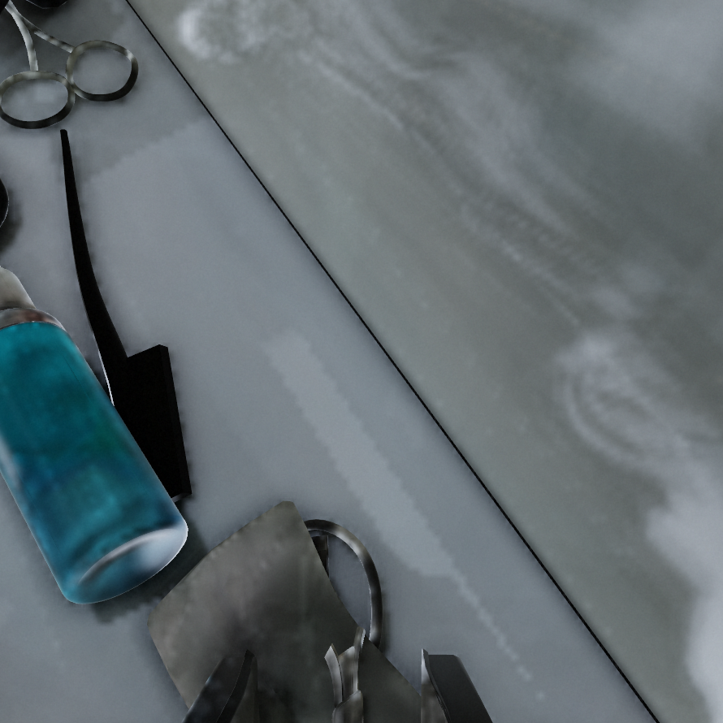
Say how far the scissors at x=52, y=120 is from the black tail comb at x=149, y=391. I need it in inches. Around 4.1 in
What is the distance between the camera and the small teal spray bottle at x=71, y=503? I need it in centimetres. Around 14.2 cm
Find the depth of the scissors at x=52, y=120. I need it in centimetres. Around 23.3 cm
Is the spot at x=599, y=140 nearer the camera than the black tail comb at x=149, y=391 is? Yes
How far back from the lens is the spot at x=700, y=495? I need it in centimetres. Around 10.9 cm
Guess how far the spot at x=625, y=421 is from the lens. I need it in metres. Around 0.118 m
